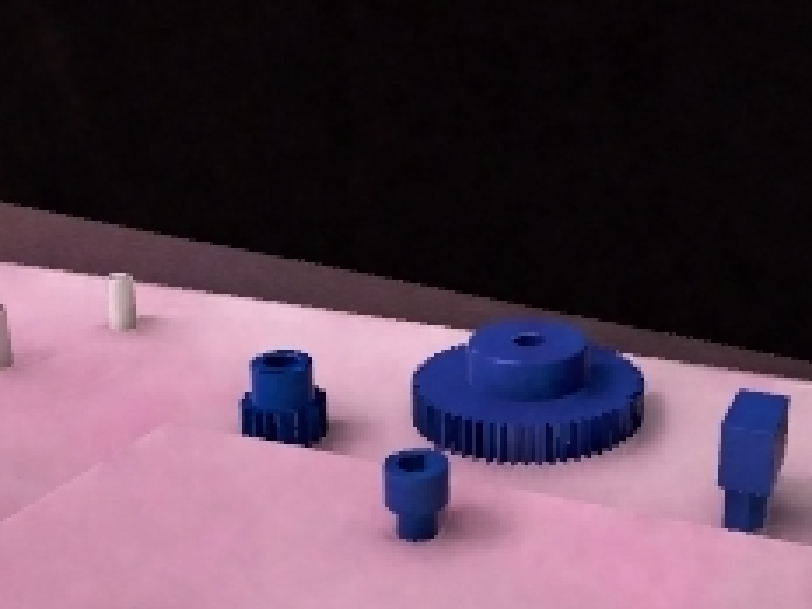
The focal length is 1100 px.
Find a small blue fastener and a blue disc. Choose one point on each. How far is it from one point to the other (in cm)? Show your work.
Small blue fastener: at (407, 498), depth ≈ 20.0 cm
Blue disc: at (481, 411), depth ≈ 26.9 cm
Offset in the image plane ≈ 1.0 cm
Depth offset = 26.9 − 20.0 = 6.9 cm
Straight-line distance = √(offset in the image plane² + depth offset²) = √(1.0² + 6.9²) = 7.0 cm
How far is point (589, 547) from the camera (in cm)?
20.3
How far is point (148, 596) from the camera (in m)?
0.19
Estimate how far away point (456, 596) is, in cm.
18.8
